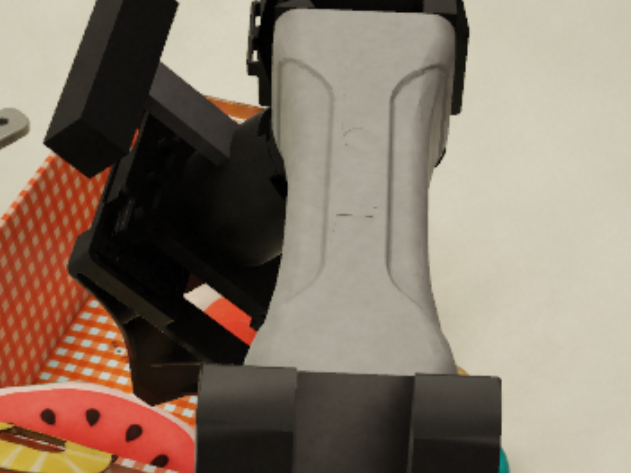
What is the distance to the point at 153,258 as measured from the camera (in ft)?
2.89

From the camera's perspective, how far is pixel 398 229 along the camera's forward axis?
2.174 feet

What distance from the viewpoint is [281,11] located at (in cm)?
74.5

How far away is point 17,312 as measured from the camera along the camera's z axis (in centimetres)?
108.7

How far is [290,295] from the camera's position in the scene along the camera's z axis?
0.64 metres

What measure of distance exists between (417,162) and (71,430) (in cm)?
38.1

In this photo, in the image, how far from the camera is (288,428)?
0.60 meters

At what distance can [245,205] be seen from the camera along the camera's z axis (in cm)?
85.9

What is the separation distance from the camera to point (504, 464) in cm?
106.0

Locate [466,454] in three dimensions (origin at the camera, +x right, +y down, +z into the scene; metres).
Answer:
(0.044, 0.063, 0.597)

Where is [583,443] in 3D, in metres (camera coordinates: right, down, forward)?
(0.143, 0.111, 1.095)

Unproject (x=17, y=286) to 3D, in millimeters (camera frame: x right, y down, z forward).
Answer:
(-157, 27, 1085)

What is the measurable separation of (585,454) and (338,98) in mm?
437

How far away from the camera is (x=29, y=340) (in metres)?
1.10
